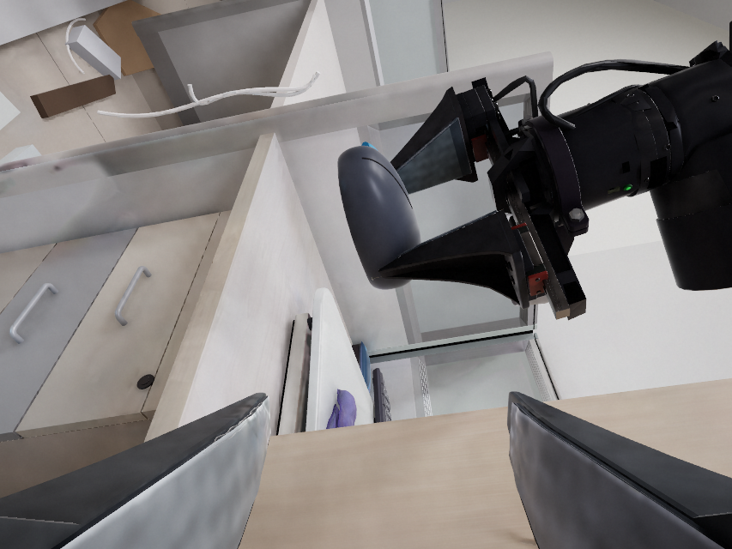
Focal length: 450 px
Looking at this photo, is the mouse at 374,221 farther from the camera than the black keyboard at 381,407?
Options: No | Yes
No
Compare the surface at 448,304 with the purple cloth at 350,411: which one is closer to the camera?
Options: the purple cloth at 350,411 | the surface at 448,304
the purple cloth at 350,411
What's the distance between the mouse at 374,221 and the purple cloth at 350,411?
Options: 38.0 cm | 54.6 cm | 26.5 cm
38.0 cm
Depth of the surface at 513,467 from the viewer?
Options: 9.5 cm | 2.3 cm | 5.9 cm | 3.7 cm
9.5 cm
